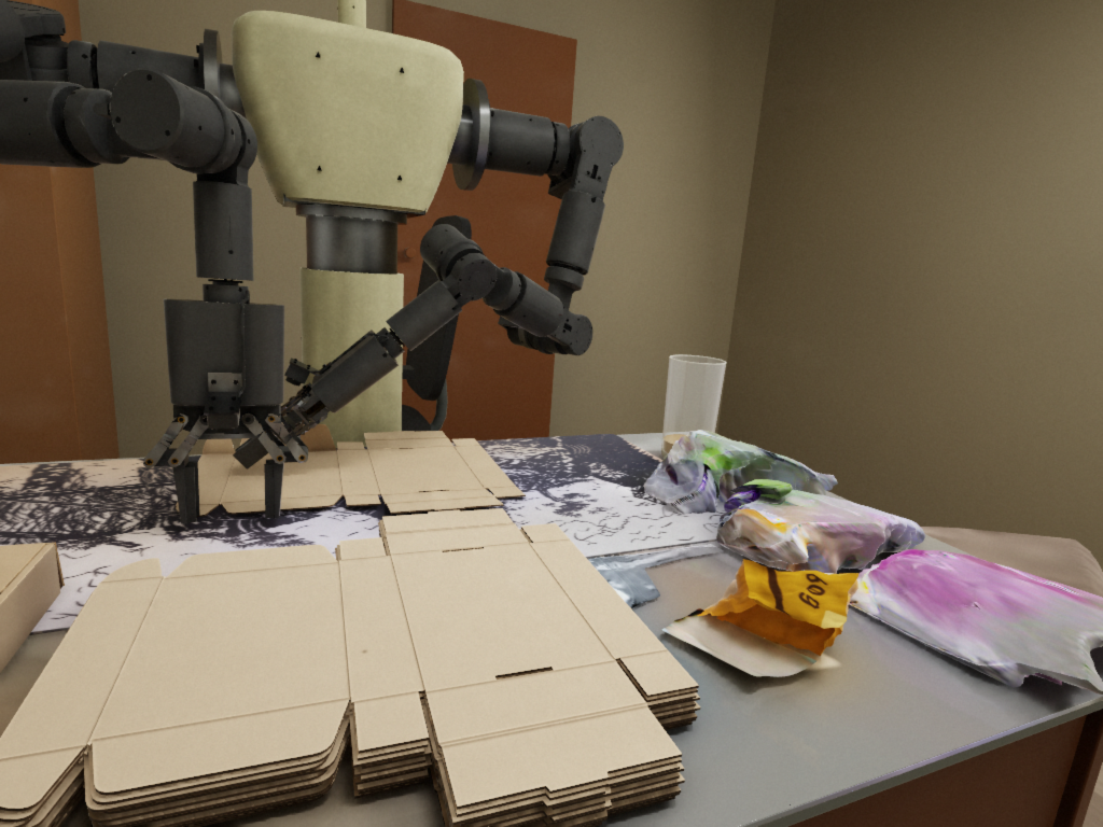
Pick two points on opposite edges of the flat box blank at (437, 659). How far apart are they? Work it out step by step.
Actual size ≈ 37.6 cm
Opposite edges: (49, 661), (675, 658)
Apparent size = sqrt((675 - 49)^2 + (661 - 658)^2) = 626 px
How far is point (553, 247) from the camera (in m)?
1.036
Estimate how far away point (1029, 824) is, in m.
0.554
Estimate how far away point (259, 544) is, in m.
0.586
